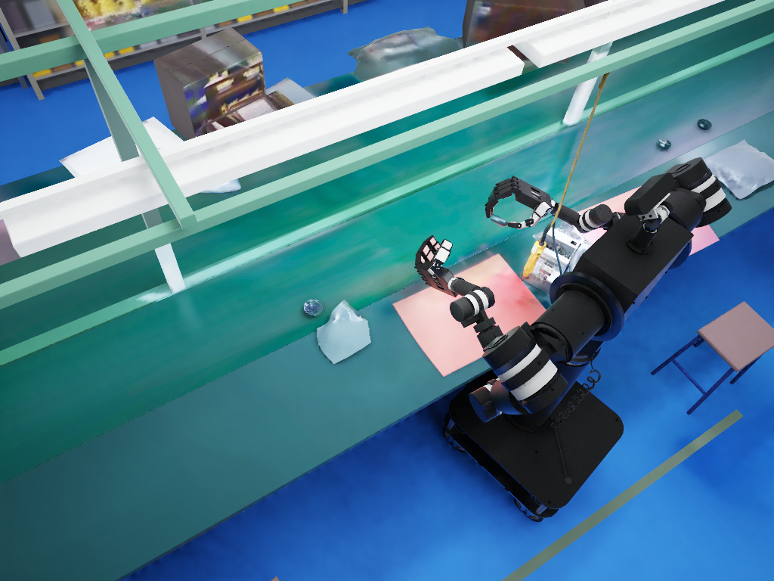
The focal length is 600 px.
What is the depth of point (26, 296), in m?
1.05
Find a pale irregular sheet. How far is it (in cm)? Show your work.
Pixel: (342, 340)
Opposite edges: (328, 320), (358, 350)
Apparent size = √((358 − 328)² + (350 − 320)²) = 42 px
Actual size ≈ 15.4 cm
Distance = focal length × actual size / apparent size = 600 × 15.4 / 42 = 220.0 cm
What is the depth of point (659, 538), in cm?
266.3
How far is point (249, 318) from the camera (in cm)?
221.3
